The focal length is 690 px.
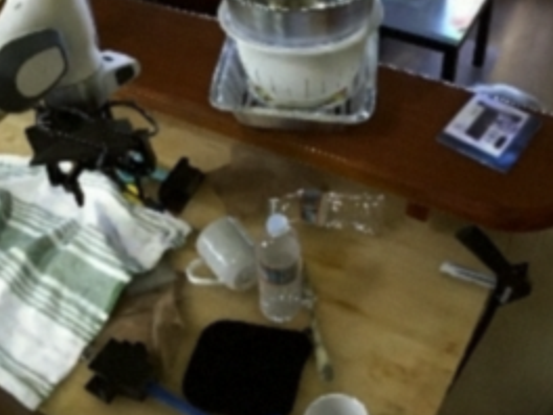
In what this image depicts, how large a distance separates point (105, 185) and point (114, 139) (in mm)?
457

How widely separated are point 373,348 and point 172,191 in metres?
0.460

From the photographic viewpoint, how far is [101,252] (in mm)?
1092

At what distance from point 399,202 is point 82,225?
56.2 cm

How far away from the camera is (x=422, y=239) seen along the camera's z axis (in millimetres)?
1145

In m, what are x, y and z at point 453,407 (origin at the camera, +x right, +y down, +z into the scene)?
(0.470, 0.528, 1.719)

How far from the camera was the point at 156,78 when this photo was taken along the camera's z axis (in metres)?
1.219

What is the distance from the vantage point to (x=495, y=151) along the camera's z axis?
105.0 centimetres

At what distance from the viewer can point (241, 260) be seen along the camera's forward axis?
1.031 metres

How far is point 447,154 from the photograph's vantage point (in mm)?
1056

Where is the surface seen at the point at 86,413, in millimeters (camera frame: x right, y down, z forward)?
(-269, 301, 933)

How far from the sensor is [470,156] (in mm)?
1049

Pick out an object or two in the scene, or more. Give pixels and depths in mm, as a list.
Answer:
- crumpled brown sheet (164, 344): 997 mm
- water bottle (288, 302): 1002 mm
- white mug (231, 246): 1044 mm
- black pot holder (267, 372): 969 mm

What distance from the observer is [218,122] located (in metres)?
1.144
